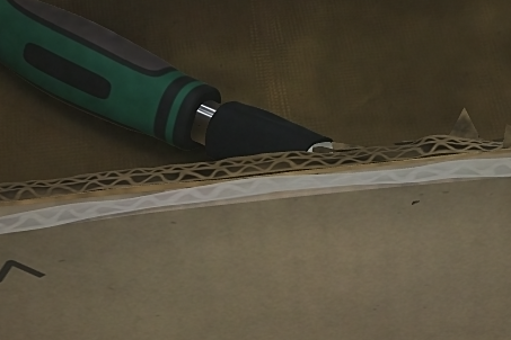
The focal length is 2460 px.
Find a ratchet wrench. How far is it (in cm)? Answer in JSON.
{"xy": [26, 33], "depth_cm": 72.8}
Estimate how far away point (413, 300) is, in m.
0.593
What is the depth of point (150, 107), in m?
0.712
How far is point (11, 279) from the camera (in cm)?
56.8
